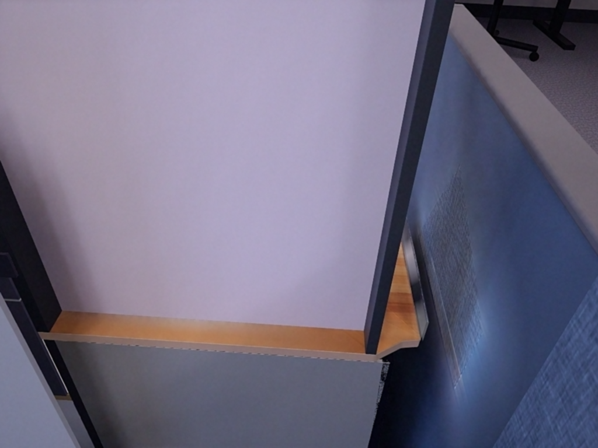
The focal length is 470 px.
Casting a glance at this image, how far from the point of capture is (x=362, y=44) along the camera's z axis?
31.2 centimetres

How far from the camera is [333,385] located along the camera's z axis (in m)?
0.508

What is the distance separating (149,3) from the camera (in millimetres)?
303

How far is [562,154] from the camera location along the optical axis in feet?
1.073

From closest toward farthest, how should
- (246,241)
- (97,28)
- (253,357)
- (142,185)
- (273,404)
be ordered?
(97,28)
(142,185)
(246,241)
(253,357)
(273,404)

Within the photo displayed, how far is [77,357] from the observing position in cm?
50.2

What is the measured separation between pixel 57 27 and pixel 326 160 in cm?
20.9

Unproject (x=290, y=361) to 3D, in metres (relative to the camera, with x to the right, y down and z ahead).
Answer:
(-0.009, 0.144, 0.486)

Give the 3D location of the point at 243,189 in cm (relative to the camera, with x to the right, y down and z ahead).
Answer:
(-4.7, -2.9, 39.0)

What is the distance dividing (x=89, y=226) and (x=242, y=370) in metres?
0.216

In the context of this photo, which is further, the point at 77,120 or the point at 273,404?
the point at 273,404

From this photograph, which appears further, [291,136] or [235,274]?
[235,274]

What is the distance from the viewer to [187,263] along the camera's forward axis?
0.447 meters

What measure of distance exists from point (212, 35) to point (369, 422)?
456mm

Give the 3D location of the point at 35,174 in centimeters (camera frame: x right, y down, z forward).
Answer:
(-22.1, -4.2, 39.1)

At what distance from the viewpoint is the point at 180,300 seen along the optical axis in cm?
48.0

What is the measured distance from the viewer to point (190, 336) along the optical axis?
0.480m

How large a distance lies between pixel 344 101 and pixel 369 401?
0.346 m

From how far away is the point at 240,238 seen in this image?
16.68 inches

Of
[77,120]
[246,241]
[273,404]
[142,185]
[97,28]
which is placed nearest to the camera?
[97,28]

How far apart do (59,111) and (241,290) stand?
227 mm

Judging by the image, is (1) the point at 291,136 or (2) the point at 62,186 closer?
(1) the point at 291,136

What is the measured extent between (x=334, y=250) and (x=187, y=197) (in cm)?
14.0
